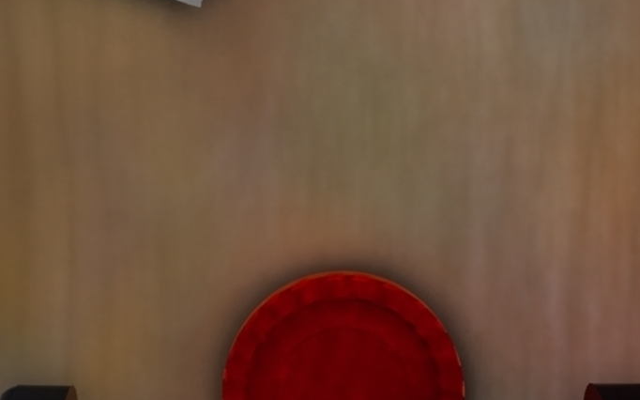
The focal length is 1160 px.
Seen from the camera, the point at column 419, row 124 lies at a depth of 15.6 cm.
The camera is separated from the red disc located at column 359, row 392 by 15.3 cm.
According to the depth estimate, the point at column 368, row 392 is 15.3 cm from the camera.
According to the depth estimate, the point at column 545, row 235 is 15.7 cm from the camera.
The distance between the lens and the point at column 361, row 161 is 15.6 cm.
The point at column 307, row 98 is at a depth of 15.5 cm.
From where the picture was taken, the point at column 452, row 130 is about 15.6 cm away.
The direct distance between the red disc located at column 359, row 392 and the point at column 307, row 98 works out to 4.0 cm.
